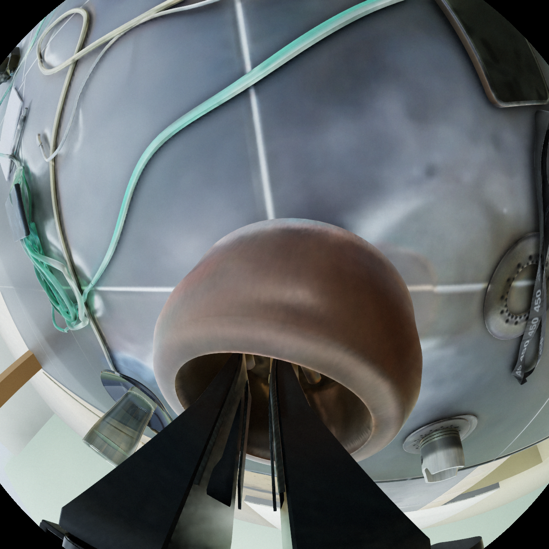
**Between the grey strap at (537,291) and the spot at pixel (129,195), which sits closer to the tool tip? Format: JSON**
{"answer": "spot at pixel (129,195)"}

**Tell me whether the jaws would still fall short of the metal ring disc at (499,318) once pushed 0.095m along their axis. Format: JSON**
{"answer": false}

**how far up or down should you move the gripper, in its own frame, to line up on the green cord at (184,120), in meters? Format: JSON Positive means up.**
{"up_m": 0.102}

